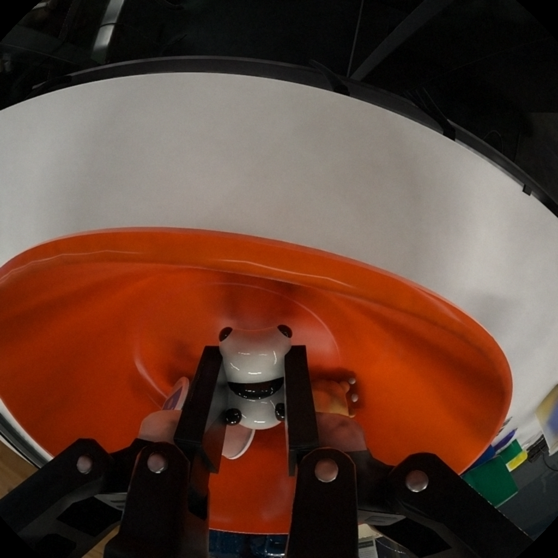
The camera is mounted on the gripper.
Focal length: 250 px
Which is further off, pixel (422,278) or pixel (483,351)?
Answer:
pixel (422,278)
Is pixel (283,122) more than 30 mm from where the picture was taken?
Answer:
Yep
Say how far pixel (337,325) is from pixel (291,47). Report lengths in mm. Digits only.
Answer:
922
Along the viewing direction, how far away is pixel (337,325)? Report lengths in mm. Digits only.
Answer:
100
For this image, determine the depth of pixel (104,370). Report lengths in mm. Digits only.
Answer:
94
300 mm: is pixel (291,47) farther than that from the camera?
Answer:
Yep
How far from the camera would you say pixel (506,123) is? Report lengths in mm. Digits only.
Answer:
632
